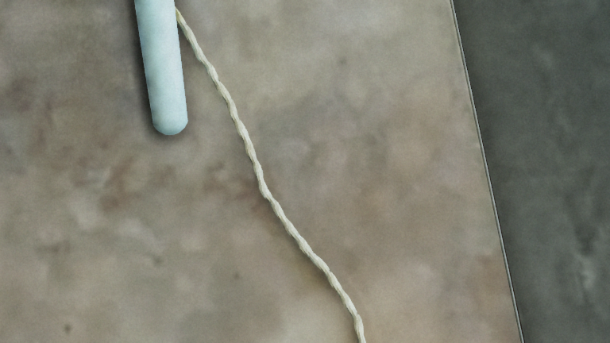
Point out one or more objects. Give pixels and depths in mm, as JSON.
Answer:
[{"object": "marker", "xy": [151, 21], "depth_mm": 401}, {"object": "string", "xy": [318, 262], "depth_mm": 386}]

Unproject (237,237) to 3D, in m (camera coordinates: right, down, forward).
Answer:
(-0.016, 0.016, 0.390)

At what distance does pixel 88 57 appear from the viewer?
0.408 m

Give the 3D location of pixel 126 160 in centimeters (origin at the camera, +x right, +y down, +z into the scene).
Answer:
(-4.3, -0.3, 39.8)

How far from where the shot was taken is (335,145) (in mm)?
400

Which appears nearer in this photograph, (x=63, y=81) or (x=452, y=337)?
(x=452, y=337)

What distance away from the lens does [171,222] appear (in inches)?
15.41

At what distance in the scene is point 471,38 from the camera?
416mm

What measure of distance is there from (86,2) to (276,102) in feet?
0.181

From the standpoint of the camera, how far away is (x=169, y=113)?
0.392 m

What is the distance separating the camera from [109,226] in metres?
0.391

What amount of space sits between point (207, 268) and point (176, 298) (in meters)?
0.010

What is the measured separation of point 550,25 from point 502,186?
1.82 inches

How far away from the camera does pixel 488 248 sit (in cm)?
39.0

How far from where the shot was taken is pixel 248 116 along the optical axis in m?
0.403

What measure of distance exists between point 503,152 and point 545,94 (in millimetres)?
19

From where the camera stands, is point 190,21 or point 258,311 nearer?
point 258,311
